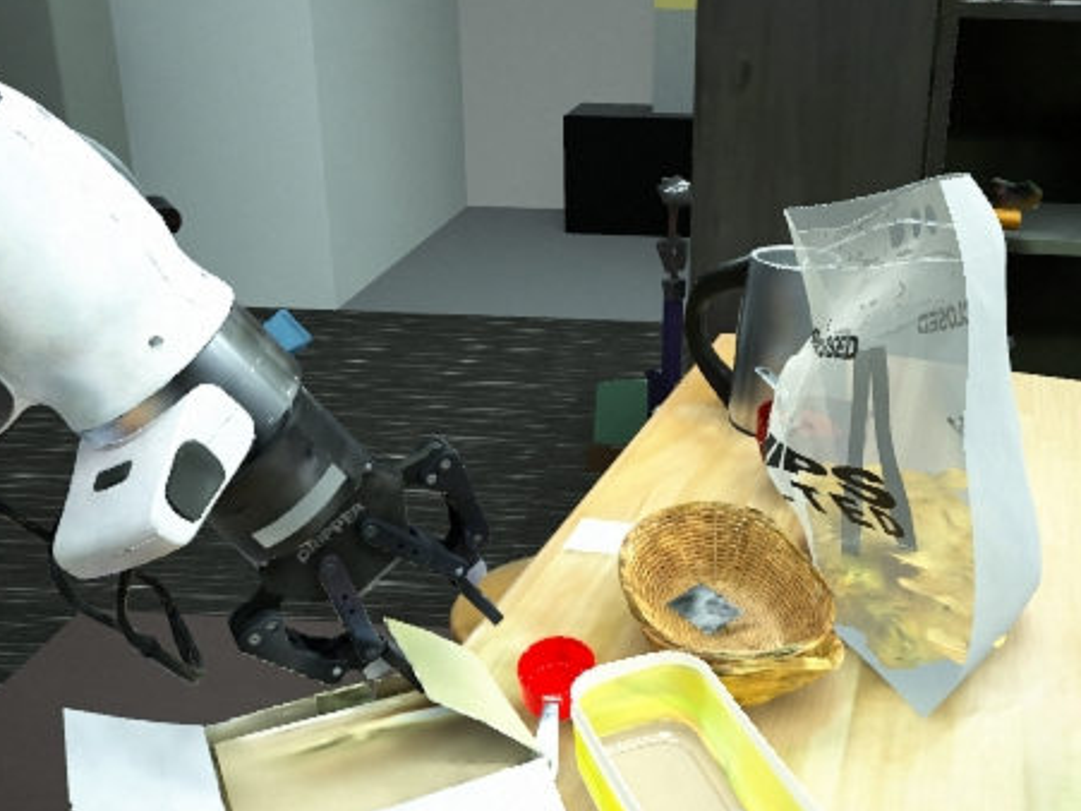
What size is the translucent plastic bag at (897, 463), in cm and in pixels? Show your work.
True size ≈ 45.9 cm
Edges: (866, 197), (928, 714)
Apparent size = √((928 − 866)² + (714 − 197)²) = 521 px
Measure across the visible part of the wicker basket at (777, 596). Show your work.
True size ≈ 16.4 cm
Edges: (623, 592), (819, 571)
Apparent size = √((819 − 623)² + (592 − 571)²) = 197 px
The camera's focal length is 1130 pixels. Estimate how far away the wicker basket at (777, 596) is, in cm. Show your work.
Distance from the camera = focal length × true size / apparent size = 1130 × 16.4 / 197 = 94.1 cm
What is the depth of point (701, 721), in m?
0.843
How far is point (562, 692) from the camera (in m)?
0.902
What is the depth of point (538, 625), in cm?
100.9
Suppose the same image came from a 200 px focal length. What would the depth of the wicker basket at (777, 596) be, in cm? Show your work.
Distance from the camera = focal length × true size / apparent size = 200 × 16.4 / 197 = 16.6 cm
